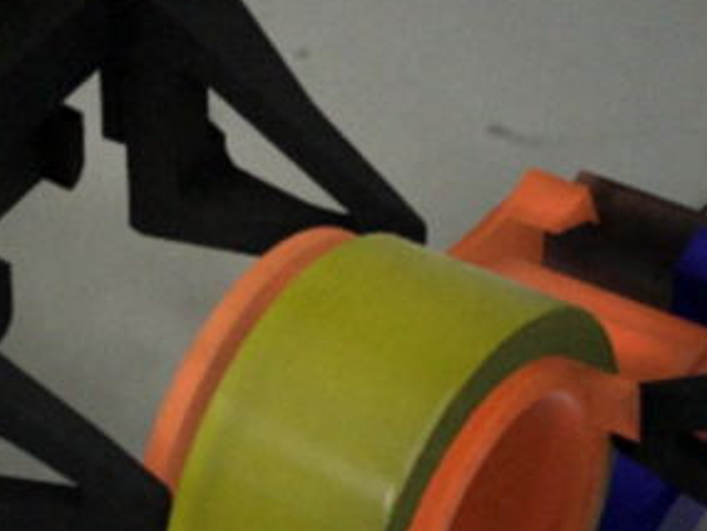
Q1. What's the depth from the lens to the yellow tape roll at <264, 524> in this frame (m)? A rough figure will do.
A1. 0.65

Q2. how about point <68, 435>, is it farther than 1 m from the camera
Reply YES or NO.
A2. NO

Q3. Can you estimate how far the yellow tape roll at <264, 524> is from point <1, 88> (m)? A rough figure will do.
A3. 0.11

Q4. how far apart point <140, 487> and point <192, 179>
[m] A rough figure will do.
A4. 0.11

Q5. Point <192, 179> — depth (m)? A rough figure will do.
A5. 0.75

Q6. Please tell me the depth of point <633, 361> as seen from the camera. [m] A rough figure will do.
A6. 0.74

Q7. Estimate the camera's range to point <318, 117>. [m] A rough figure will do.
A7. 0.72

